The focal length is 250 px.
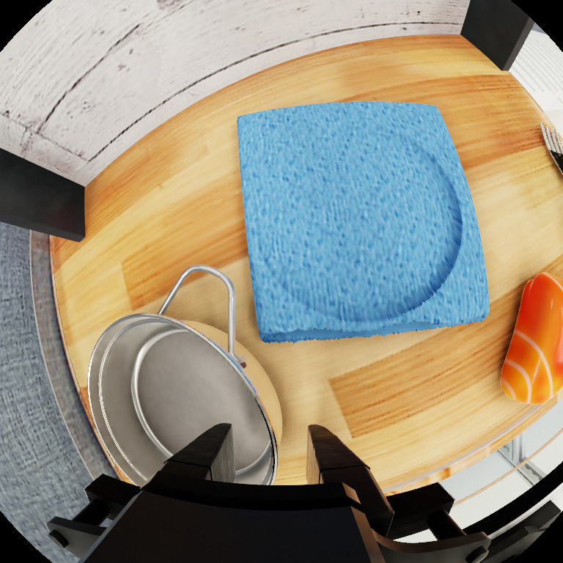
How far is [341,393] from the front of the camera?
3.86 inches

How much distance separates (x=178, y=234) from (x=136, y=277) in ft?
0.119

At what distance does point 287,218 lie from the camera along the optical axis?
0.104 meters

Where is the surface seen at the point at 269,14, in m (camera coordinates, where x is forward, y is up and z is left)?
(0.081, 0.148, 0.007)

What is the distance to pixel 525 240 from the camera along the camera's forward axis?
8.3 centimetres

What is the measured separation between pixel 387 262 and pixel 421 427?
0.078 m

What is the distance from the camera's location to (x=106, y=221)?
137mm

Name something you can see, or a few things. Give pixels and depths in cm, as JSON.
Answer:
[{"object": "blue cloth", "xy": [390, 240], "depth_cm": 9.6}]

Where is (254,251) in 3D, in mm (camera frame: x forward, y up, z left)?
(103, 12, 11)

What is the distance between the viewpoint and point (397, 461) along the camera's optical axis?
0.088 meters

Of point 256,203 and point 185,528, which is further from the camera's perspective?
point 256,203

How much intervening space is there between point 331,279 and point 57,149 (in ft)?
0.628

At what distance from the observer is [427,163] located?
93 millimetres

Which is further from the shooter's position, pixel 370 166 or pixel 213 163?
pixel 213 163

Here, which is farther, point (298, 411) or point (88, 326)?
point (88, 326)

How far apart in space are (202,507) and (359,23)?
0.708 feet

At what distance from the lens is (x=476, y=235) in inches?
3.30

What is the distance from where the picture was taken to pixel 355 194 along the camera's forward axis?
9.9 cm
